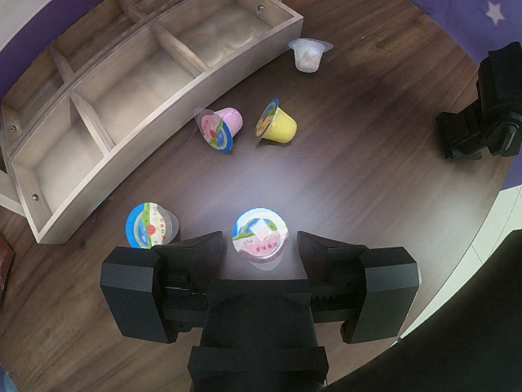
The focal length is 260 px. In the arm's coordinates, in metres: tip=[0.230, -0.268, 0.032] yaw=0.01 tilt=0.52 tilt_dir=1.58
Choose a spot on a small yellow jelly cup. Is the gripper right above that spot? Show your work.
Small yellow jelly cup: at (284, 127)
Spot straight below the gripper: (259, 235)
Offset right in the image: about 0.024 m
Offset up in the image: about 0.103 m
Image right, in the arm's axes = (cos(yaw), sin(yaw)) = (cos(0.01), sin(0.01)) = (1.000, 0.010)
Image up, in the arm's axes = (-sin(yaw), cos(yaw)) = (-0.010, 1.000)
Move = offset right * image right + offset up * image up = 0.024 * (1.000, 0.010) + 0.103 * (-0.010, 1.000) = (0.023, 0.103) m
Goal = tip + move = (0.230, -0.268) + (0.023, 0.103) = (0.253, -0.165) m
Distance to move = sqrt(0.023^2 + 0.103^2) = 0.106 m
Lined up (within 0.02 m)? 0.106 >= 0.02, so no
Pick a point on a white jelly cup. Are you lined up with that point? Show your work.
White jelly cup: at (305, 48)
Spot straight below the gripper: (259, 235)
Offset right in the image: about 0.052 m
Offset up in the image: about 0.205 m
Image right, in the arm's axes = (cos(yaw), sin(yaw)) = (cos(0.01), sin(0.01)) = (1.000, 0.010)
Image up, in the arm's axes = (-sin(yaw), cos(yaw)) = (-0.010, 1.000)
Move = offset right * image right + offset up * image up = 0.052 * (1.000, 0.010) + 0.205 * (-0.010, 1.000) = (0.050, 0.206) m
Goal = tip + move = (0.230, -0.268) + (0.050, 0.206) = (0.280, -0.062) m
Distance to move = sqrt(0.050^2 + 0.206^2) = 0.212 m
Lined up (within 0.02 m)? 0.212 >= 0.02, so no
